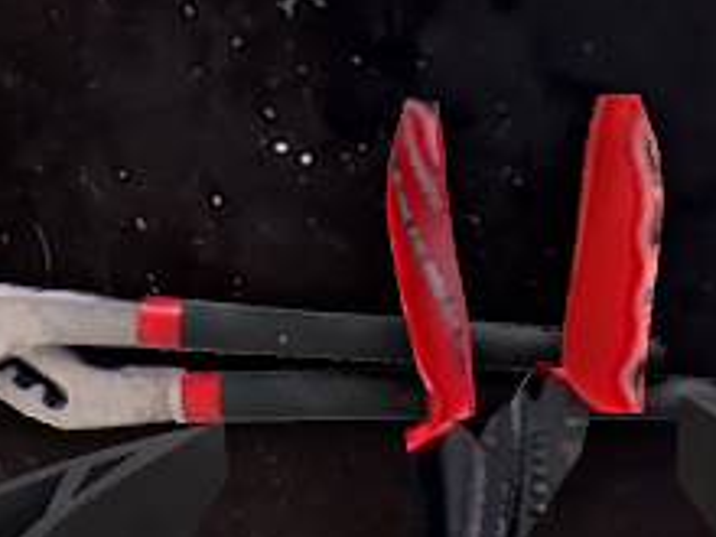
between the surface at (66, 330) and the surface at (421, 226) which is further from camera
the surface at (66, 330)
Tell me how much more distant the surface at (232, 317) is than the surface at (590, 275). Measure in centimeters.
2.6 cm
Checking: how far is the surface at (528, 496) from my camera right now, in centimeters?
17.1 cm
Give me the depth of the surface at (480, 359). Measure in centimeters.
17.8 cm
